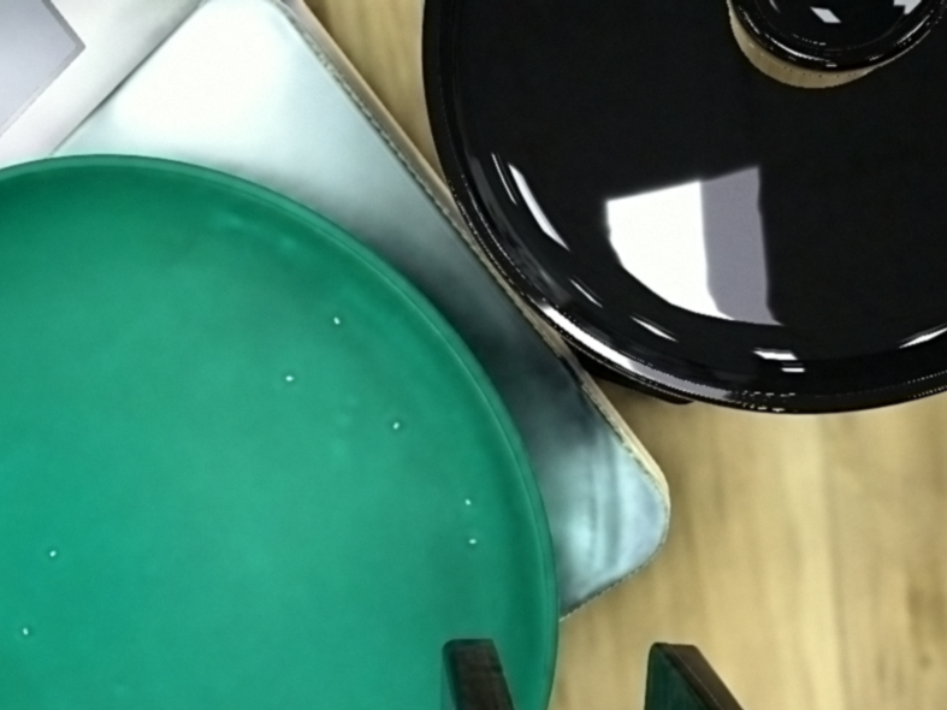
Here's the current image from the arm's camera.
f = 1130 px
Seen from the gripper's frame, the fingertips reach the surface at column 643, row 519 by moving 2.8 cm to the right, 0.6 cm up and 7.4 cm forward.
Seen from the gripper's frame, the fingertips reach the surface at column 66, row 296 by moving 9.8 cm to the left, 5.0 cm up and 10.0 cm forward.
The surface at column 382, row 660 has a depth from the camera of 25.6 cm.
The sideways correction needed to align the end effector with the surface at column 382, row 660 is 2.6 cm to the left.
